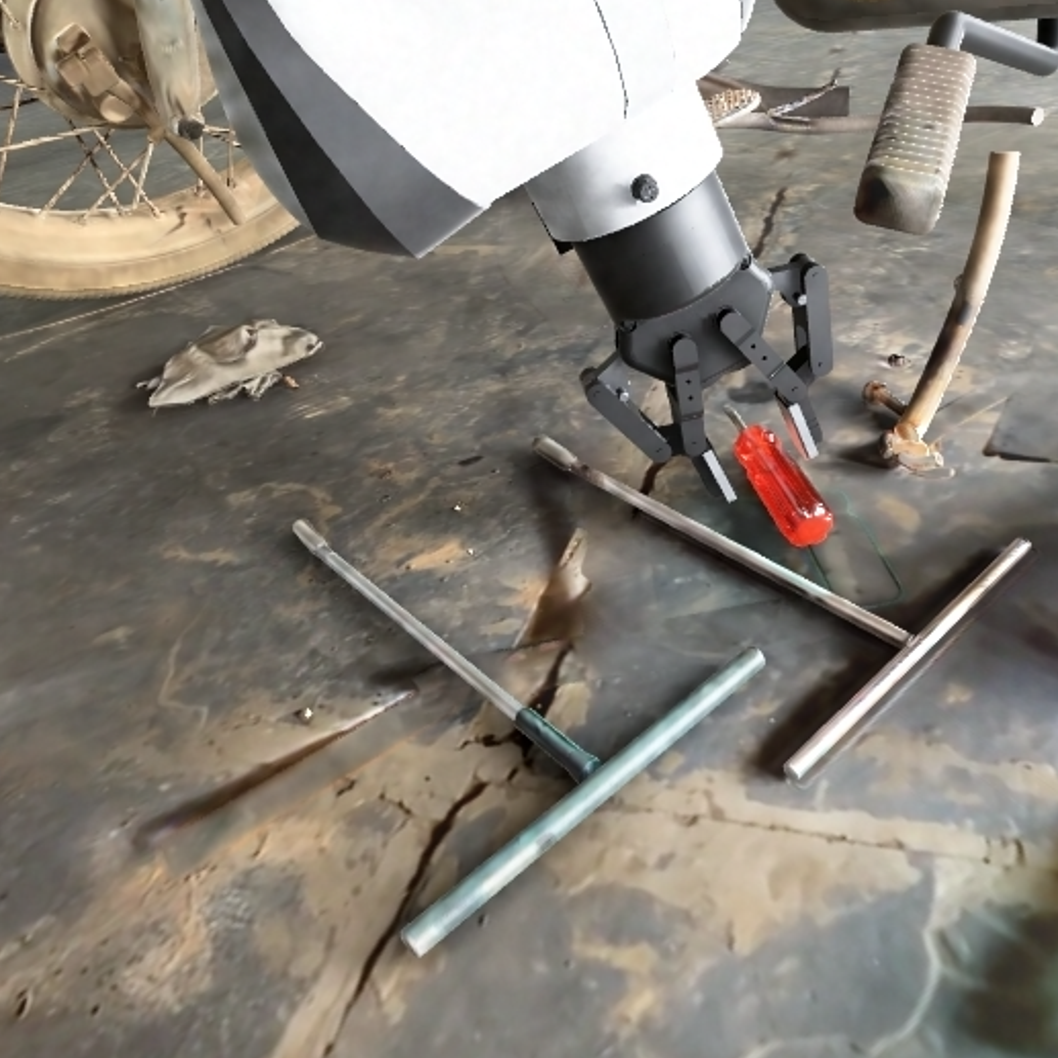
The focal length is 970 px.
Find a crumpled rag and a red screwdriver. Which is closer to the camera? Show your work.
Crumpled rag: pixel (248, 355), depth ≈ 77.5 cm
Red screwdriver: pixel (790, 502), depth ≈ 51.6 cm
Comparison: 51.6 < 77.5
Closer to the camera: red screwdriver
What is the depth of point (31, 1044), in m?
0.350
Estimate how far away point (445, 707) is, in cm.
46.2
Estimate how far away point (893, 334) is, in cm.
71.6
